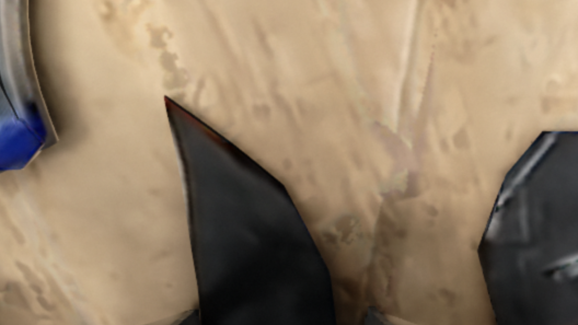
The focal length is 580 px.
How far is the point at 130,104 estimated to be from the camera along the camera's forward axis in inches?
6.88

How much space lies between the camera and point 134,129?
17.8cm

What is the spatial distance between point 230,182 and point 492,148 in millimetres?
83

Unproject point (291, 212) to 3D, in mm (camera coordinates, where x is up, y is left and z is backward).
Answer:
(-16, -1, -187)

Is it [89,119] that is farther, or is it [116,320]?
[116,320]

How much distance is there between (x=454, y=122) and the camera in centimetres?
17.8

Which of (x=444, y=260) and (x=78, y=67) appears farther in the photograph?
(x=444, y=260)

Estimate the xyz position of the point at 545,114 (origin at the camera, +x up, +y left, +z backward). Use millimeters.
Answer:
(15, -78, -177)

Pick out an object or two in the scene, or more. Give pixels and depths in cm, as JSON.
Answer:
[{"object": "small dark scrap", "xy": [558, 212], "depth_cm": 18.8}, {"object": "dark pointed scrap", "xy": [235, 212], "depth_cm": 18.6}]

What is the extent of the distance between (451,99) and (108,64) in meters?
0.103

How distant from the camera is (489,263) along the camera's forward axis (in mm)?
195

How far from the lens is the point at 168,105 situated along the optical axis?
171mm

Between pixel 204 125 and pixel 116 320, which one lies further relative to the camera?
pixel 116 320

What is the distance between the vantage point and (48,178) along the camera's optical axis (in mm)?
184

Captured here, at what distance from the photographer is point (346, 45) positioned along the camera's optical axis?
16.8 centimetres

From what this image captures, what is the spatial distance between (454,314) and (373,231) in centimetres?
4.6

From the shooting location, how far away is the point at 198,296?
20.0 centimetres

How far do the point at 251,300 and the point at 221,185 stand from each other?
45 mm
